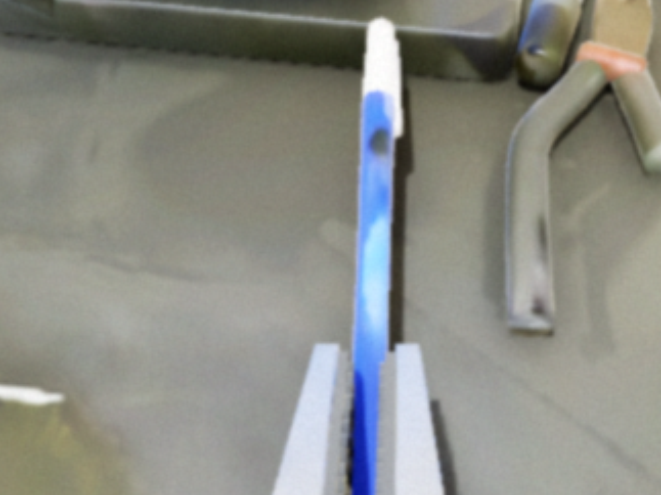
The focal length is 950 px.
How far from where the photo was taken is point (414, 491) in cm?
14.1

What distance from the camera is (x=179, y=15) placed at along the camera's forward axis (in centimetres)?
29.3

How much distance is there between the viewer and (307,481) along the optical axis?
144mm

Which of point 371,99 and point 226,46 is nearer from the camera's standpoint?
point 371,99

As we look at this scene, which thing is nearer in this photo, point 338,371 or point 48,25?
point 338,371

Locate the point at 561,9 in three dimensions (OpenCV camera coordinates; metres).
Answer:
(0.070, -0.072, 0.284)

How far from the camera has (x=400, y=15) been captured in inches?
11.14

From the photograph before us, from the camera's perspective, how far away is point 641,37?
0.283 meters

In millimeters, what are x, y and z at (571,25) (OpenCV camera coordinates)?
(73, -67, 284)

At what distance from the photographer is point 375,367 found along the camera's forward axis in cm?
19.2

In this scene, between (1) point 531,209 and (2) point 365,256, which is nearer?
(2) point 365,256

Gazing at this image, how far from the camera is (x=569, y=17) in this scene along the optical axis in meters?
0.284

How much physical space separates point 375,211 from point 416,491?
9.1cm

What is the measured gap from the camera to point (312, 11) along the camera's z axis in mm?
286

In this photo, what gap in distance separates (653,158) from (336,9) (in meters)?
0.103

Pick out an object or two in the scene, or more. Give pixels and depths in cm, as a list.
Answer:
- pliers [551,113]: 26.1 cm

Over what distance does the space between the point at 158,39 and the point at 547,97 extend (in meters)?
0.122

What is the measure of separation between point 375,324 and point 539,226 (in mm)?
59
